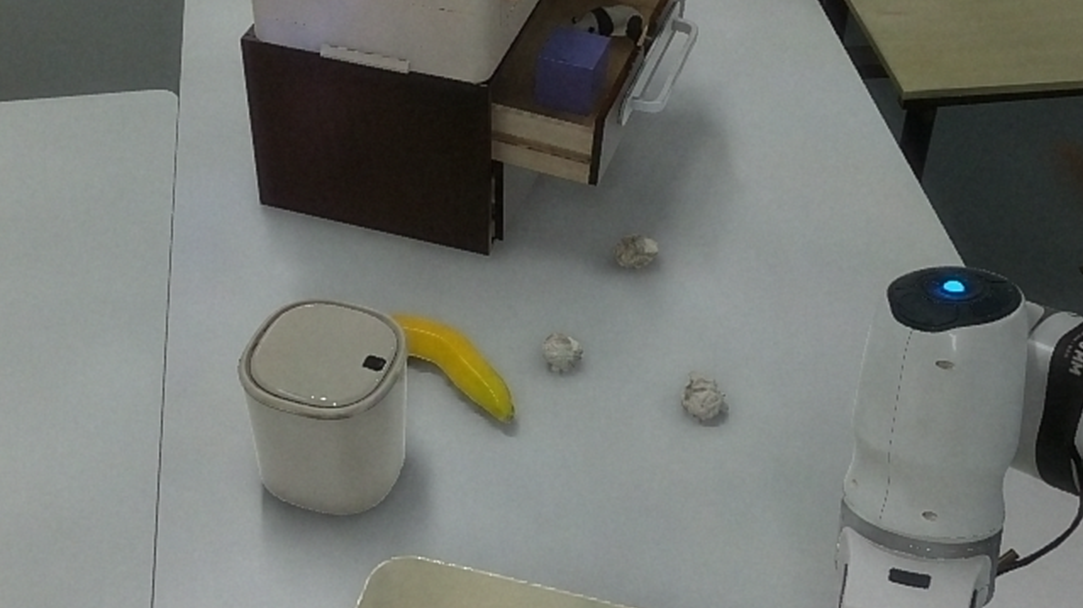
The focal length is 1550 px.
breadth of the beige lidded container: 0.4 feet
measured depth of the purple block: 5.1 feet
more remote of the dark brown cabinet and the beige lidded container: the dark brown cabinet
